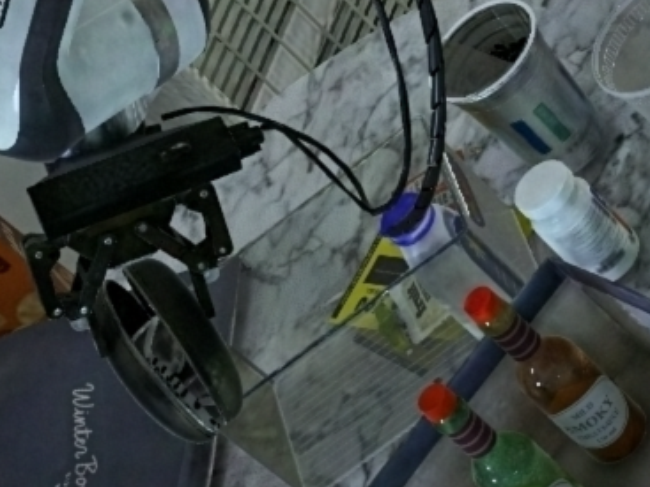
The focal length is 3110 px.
The green bottle near <493, 466> is less than 300 cm from camera, true? Write 1 for yes and 0 for no.

1

Quick check: how far is pixel <643, 394> from the green bottle near <493, 466> in centimeters?

Straight line: 17 cm.

what depth is pixel <103, 15> at
Measure in centimeters.

It's about 199 cm away.

Depth of pixel <643, 394> from the viewer in centimeters?

222 cm or so.

How far back from the lens is the hot sauce bottle near <601, 401> in centimeters?

216 cm, roughly.

